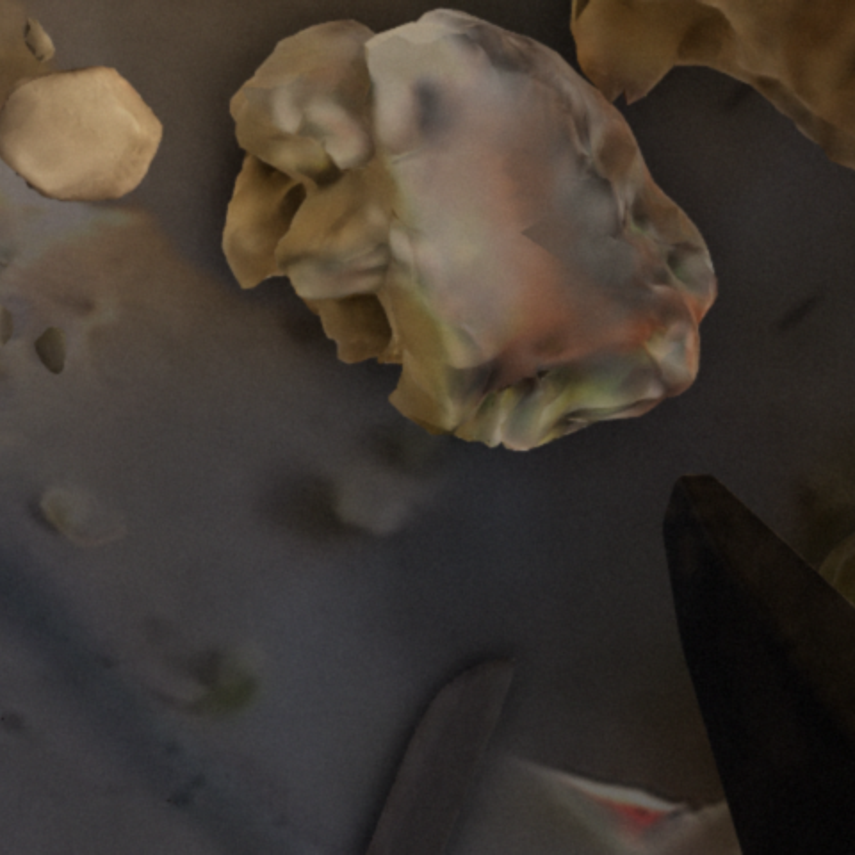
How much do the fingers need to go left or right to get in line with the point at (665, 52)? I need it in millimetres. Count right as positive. +51
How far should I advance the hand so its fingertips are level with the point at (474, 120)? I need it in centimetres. 4.7
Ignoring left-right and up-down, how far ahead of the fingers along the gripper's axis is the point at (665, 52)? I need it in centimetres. 6.4
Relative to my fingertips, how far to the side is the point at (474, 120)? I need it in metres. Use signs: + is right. +0.021
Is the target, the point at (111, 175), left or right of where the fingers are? left
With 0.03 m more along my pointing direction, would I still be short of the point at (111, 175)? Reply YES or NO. YES
